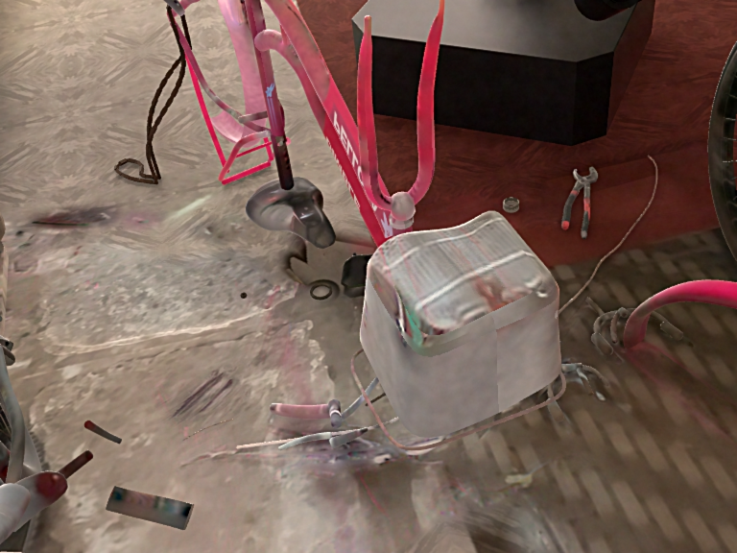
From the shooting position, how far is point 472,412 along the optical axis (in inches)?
49.88

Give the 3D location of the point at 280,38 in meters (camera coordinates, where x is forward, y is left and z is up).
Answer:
(1.516, 0.146, 0.394)

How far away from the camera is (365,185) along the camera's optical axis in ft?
4.299

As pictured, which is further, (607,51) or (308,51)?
(607,51)

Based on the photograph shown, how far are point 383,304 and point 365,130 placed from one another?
0.238 metres

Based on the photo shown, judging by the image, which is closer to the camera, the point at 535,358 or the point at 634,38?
the point at 535,358

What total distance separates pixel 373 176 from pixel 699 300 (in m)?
0.504

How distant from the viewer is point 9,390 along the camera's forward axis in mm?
1345

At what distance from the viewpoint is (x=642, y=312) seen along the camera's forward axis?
4.811 feet

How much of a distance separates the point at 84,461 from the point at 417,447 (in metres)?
0.448

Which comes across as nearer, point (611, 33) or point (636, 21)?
point (611, 33)

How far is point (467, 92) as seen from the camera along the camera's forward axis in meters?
2.043

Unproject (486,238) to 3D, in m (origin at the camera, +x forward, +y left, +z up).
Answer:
(1.289, -0.166, 0.053)

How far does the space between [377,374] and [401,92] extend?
949 millimetres

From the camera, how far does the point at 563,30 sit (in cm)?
198.3

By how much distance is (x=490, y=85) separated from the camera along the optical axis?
2006 millimetres

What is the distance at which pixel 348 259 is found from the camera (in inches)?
71.33
